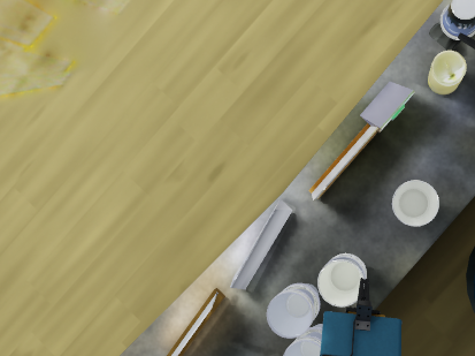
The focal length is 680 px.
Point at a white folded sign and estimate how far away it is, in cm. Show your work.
Pixel: (283, 211)
Endpoints: (236, 287), (286, 204)
Size in pixels = sqrt((286 - 236)^2 + (287 - 204)^2) = 97 px
Actual size: about 22.7 cm
Depth = focal length * actual size / size in pixels = 680 * 22.7 / 97 = 159.1 cm
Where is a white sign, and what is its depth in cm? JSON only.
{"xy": [216, 293], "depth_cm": 161.3}
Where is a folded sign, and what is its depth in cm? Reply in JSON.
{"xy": [381, 110], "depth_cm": 152.5}
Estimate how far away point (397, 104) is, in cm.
147.2
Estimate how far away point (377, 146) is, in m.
1.605
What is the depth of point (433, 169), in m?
1.586
